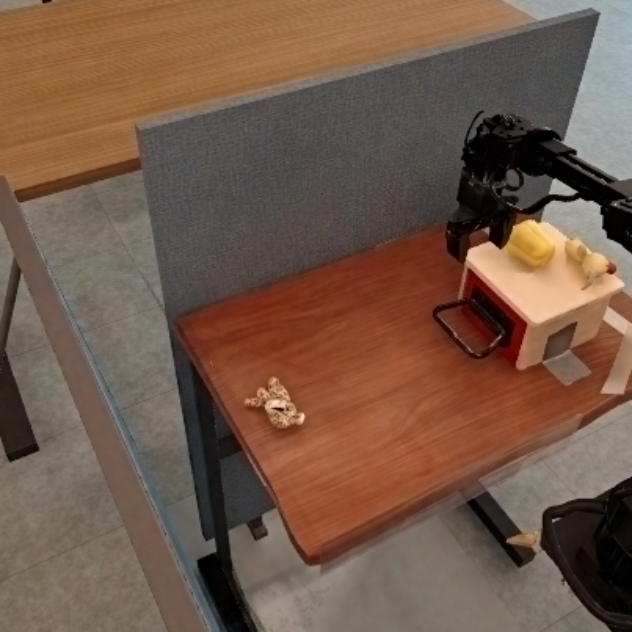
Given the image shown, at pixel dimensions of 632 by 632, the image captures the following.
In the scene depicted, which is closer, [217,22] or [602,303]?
[602,303]

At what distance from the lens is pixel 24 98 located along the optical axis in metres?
1.443

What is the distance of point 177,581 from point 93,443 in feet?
0.616

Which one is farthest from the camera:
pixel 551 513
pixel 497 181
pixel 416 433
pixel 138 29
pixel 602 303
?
pixel 138 29

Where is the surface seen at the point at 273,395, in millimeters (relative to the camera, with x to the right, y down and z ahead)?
(-52, 97, 911)

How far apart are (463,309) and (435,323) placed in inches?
1.82

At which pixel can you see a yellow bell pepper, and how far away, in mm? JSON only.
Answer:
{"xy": [518, 245], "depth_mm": 963}

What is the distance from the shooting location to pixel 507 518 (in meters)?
1.593

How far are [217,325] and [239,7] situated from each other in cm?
106.2

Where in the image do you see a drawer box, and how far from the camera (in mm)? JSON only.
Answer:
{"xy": [530, 290], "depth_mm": 941}

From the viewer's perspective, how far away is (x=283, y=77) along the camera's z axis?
59.91 inches

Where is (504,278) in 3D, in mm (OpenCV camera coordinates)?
(241, -48, 957)

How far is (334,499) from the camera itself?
2.760 ft

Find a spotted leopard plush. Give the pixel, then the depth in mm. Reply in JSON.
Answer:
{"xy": [276, 395], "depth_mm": 910}

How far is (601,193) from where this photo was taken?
664 millimetres

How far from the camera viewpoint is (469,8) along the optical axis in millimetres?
1788

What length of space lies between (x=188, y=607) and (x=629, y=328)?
0.706 meters

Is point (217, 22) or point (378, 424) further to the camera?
point (217, 22)

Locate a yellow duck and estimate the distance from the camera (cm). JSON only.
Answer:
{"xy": [602, 265], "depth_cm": 93.8}

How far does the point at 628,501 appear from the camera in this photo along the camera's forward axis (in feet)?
2.177

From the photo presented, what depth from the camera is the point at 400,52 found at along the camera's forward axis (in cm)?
161.3
